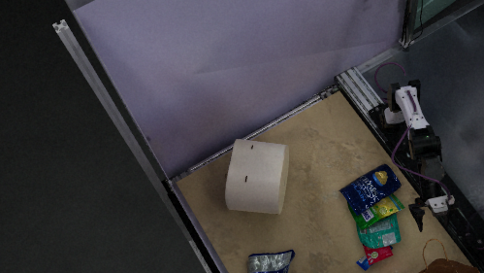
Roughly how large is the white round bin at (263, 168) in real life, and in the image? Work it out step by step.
Actual span ≈ 23.4 cm
Opposite edges: (251, 211), (260, 141)
Span in pixels = √((260 - 251)² + (211 - 141)²) = 71 px
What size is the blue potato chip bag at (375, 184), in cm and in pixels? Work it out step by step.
Actual span ≈ 20.1 cm
Opposite edges: (348, 202), (394, 173)
Span in pixels = √((394 - 348)² + (202 - 173)²) = 54 px
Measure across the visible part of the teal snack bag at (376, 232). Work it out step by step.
Actual span ≈ 13.7 cm
Opposite edges: (359, 237), (398, 228)
Span in pixels = √((398 - 359)² + (237 - 228)²) = 40 px
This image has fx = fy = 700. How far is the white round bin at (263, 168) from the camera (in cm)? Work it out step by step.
Depth = focal length × actual span / span in pixels = 700 × 23.4 / 71 = 230.7 cm
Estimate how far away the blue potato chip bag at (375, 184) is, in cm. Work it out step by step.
Depth = focal length × actual span / span in pixels = 700 × 20.1 / 54 = 260.6 cm
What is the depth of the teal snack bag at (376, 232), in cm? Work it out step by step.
Depth = focal length × actual span / span in pixels = 700 × 13.7 / 40 = 239.8 cm
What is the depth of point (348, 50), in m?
2.583
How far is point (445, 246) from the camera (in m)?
2.366
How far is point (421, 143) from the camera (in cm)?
196.5
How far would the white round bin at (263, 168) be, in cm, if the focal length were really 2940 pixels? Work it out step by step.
Depth = focal length × actual span / span in pixels = 2940 × 23.4 / 71 = 969.0 cm
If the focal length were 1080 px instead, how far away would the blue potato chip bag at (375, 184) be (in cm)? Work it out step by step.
Depth = focal length × actual span / span in pixels = 1080 × 20.1 / 54 = 402.0 cm
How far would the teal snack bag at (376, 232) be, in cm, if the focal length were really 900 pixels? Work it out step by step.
Depth = focal length × actual span / span in pixels = 900 × 13.7 / 40 = 308.2 cm
